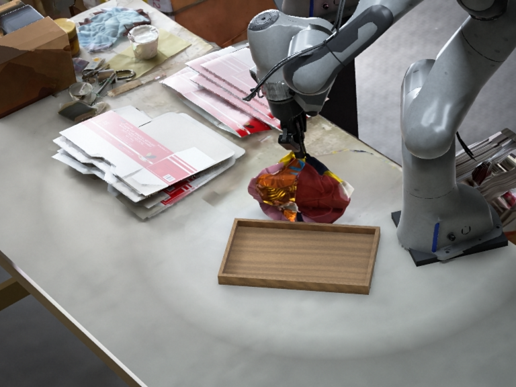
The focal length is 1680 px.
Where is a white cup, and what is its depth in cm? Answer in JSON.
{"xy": [148, 50], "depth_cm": 423.3}
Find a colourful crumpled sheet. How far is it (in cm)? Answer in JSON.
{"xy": [316, 194], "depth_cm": 362.1}
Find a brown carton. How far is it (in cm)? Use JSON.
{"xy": [1, 75], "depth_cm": 406.0}
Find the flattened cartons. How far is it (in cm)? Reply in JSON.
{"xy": [130, 191], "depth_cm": 376.5}
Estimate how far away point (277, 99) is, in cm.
346.4
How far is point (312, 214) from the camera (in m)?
3.667
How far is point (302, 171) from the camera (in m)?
3.596
